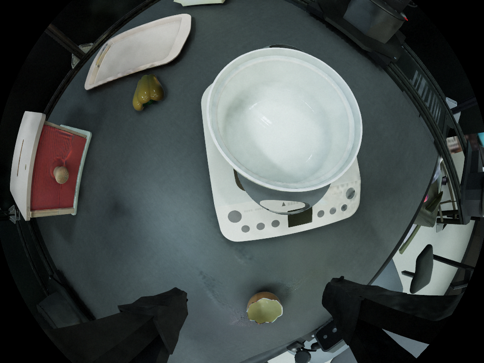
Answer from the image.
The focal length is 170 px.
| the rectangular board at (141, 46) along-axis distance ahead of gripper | 11.9 cm |
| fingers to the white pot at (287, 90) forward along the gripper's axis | 7.9 cm |
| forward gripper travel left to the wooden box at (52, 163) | 6.4 cm |
